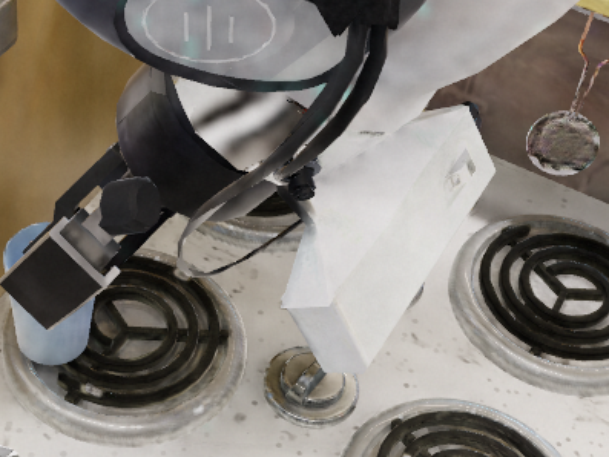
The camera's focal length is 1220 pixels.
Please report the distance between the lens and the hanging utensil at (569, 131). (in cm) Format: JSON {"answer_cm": 72.9}
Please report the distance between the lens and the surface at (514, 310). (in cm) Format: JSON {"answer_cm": 72.0}
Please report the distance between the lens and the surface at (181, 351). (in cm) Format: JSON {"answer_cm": 66.1}
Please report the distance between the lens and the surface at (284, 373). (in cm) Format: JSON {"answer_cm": 66.8}
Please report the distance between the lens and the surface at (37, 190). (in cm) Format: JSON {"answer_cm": 67.8}
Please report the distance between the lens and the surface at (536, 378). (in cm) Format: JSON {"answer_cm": 69.9}
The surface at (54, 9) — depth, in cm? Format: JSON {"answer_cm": 60.8}
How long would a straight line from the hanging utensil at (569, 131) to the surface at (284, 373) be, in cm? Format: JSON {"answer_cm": 22.4}
